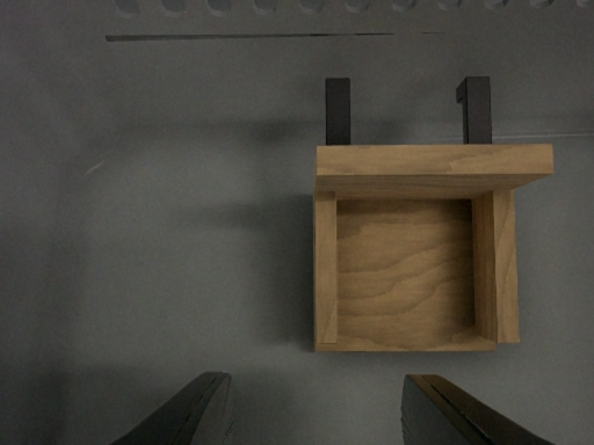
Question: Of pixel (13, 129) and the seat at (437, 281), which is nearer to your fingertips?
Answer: seat

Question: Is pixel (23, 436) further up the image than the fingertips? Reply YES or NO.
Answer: NO

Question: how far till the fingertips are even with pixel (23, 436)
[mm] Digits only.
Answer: 13

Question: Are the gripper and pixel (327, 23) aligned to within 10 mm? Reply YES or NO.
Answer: NO

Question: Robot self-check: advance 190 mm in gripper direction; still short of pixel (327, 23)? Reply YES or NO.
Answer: NO

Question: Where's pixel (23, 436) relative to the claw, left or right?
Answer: left

